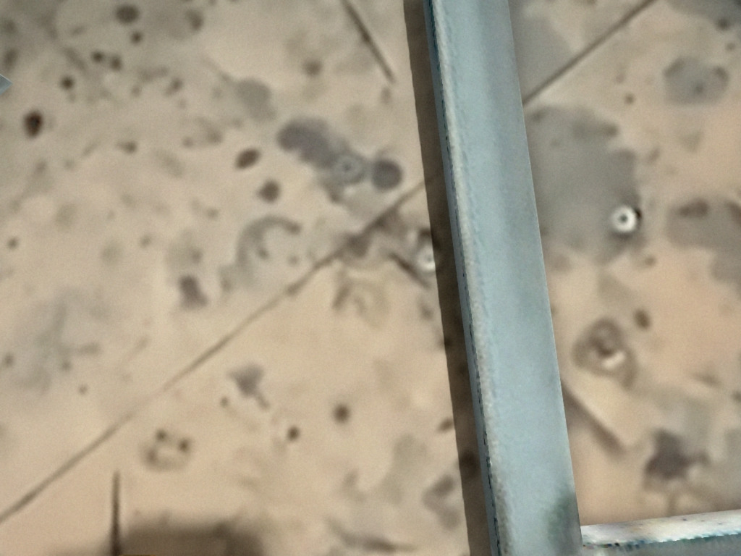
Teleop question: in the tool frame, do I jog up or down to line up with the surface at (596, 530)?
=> To aim directly at the surface at (596, 530), the end effector must shift, in its own frame, down.
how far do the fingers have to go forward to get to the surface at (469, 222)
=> 99 millimetres ahead.
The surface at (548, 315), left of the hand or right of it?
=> For the surface at (548, 315), it's right.
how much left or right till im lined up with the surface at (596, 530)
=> From here, 57 millimetres to the right.
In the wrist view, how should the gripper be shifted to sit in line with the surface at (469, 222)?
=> 20 millimetres to the right and 23 millimetres up should do it.
